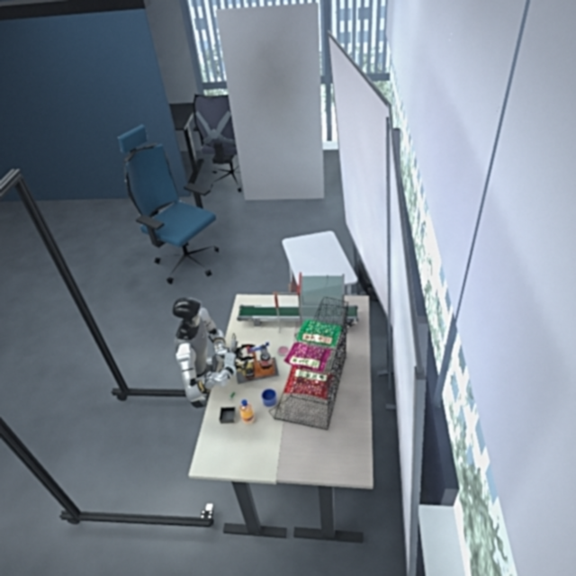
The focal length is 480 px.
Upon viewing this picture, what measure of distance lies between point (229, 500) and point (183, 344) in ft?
3.72

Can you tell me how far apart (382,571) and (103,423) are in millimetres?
2042

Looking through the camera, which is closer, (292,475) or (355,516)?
(292,475)

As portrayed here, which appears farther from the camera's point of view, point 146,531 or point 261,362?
point 146,531

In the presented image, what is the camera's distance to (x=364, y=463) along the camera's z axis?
2.18m

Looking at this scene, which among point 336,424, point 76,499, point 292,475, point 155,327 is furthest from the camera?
point 155,327

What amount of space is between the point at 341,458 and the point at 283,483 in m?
0.90

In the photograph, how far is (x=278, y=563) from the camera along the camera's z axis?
262.1 centimetres

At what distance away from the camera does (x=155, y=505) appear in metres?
2.91

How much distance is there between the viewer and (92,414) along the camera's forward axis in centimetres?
342.9

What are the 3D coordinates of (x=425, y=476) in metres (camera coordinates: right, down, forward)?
(0.816, 1.121, 2.876)

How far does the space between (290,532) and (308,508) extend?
0.17 metres

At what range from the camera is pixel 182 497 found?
2.94 metres

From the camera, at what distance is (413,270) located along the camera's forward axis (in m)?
3.49

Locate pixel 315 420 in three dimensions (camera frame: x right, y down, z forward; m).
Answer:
(0.134, 0.648, 2.360)

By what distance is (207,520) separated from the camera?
8.895 ft

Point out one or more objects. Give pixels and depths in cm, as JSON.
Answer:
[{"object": "black wire rack", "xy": [338, 369], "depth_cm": 239.4}, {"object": "green conveyor", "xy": [264, 315], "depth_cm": 281.4}]

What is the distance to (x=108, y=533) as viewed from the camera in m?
2.81
